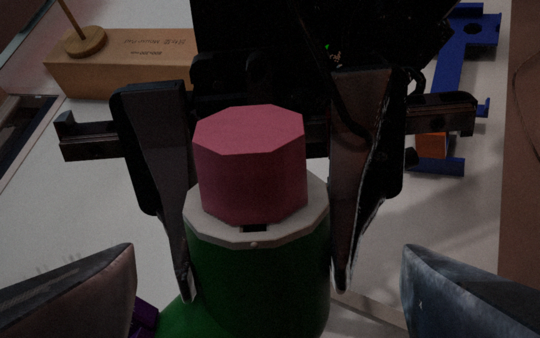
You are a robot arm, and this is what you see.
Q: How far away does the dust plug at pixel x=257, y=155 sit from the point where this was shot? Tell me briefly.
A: Along the camera's viewing axis, the dust plug at pixel x=257, y=155 is 14.0 centimetres out.
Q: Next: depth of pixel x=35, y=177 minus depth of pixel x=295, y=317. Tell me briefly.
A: Pixel x=35, y=177 is farther from the camera than pixel x=295, y=317 by 50.4 centimetres.
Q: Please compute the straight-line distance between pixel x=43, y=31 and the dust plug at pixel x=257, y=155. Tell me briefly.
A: From pixel x=43, y=31 to the dust plug at pixel x=257, y=155 it is 84.2 centimetres.
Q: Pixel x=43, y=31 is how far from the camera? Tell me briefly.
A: The camera sees pixel x=43, y=31 at a depth of 87.5 centimetres.
